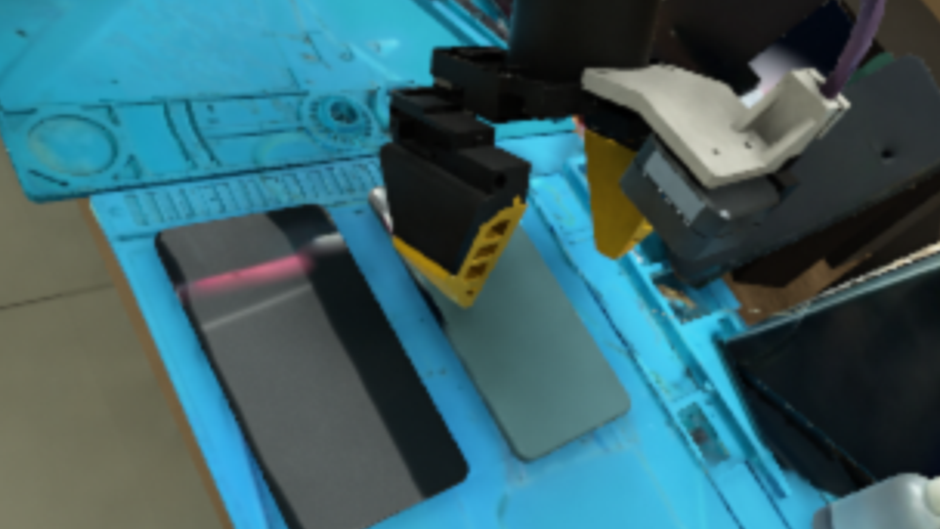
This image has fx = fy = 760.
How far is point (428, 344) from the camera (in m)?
0.36
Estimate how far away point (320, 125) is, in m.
0.39
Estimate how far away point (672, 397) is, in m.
0.41
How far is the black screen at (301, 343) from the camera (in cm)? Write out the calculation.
True size ≈ 15.0 cm
Opposite edges: (238, 216), (389, 519)
Size in the image = √((389 − 238)² + (519 − 216)²) = 339 px
Distance from the camera = focal length × true size / size in the image = 760 × 15.0 / 339 = 33.6 cm
